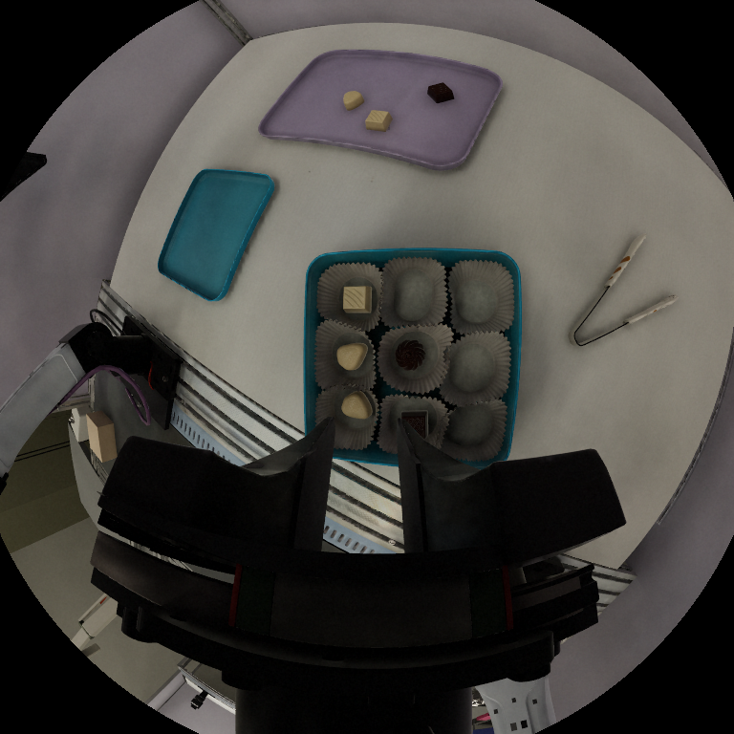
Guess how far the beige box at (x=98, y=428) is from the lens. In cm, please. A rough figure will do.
39
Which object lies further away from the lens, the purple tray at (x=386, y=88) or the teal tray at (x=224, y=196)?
teal tray
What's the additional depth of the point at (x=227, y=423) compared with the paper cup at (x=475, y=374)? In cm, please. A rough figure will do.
8
